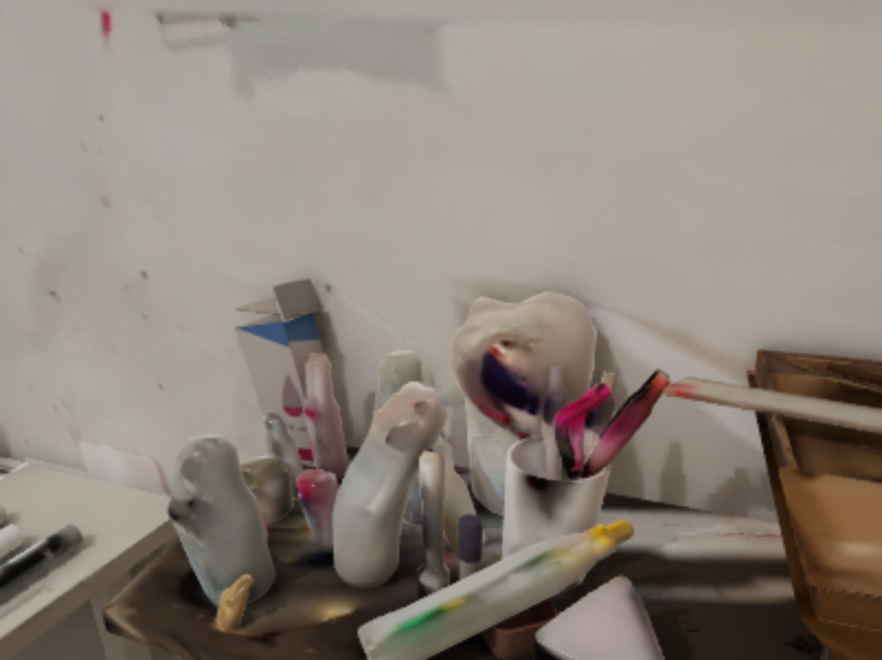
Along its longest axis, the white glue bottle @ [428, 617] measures 7 inches.
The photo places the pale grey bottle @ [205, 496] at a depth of 17 inches.
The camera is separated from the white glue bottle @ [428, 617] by 15 inches.
